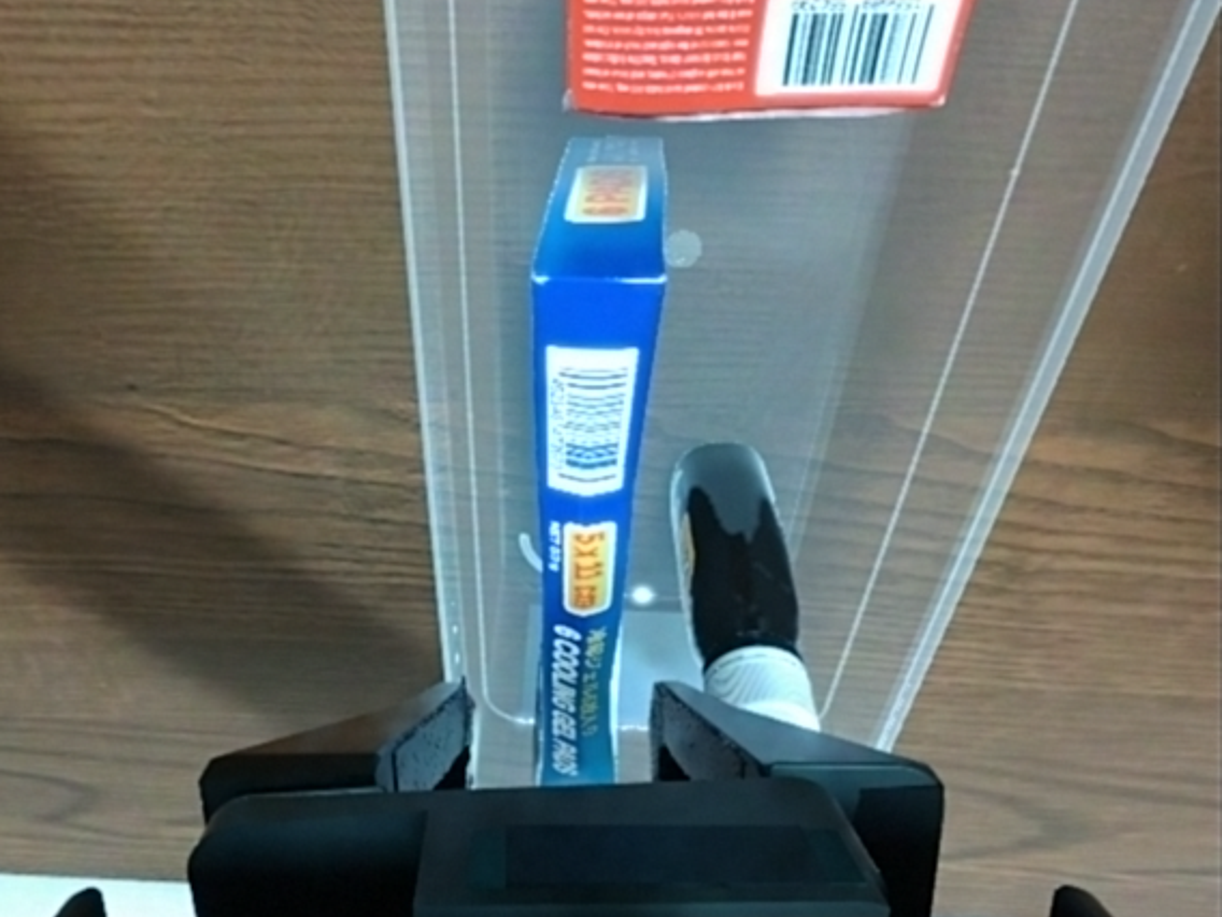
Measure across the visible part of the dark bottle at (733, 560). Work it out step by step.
True size ≈ 3.5 cm
Edges: (678, 568), (789, 554)
Apparent size = √((789 − 678)² + (568 − 554)²) = 112 px
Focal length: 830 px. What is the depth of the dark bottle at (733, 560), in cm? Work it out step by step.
Depth = focal length × true size ÷ apparent size = 830 × 3.5 ÷ 112 = 25.9 cm
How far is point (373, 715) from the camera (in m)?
0.13
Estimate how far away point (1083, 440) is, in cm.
29.4
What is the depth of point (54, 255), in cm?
27.1
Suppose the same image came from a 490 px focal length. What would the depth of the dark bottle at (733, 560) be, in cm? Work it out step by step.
Depth = focal length × true size ÷ apparent size = 490 × 3.5 ÷ 112 = 15.3 cm
